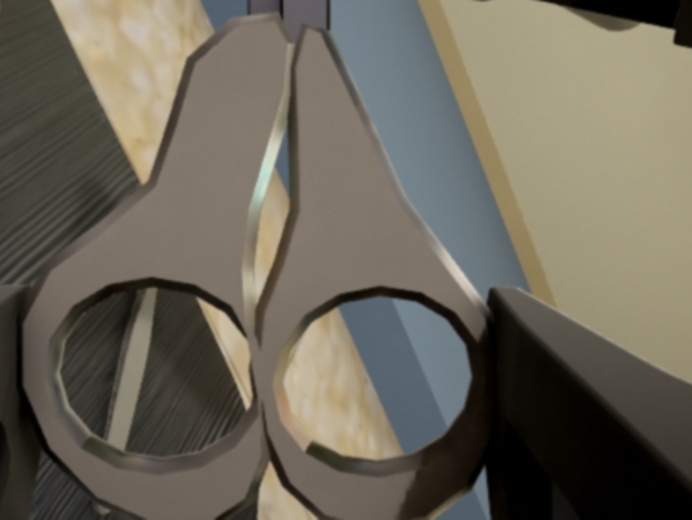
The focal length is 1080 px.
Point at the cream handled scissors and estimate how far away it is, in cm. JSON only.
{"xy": [193, 225], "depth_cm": 9.9}
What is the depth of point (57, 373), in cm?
10.1
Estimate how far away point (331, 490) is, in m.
0.10
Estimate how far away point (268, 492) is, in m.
1.03
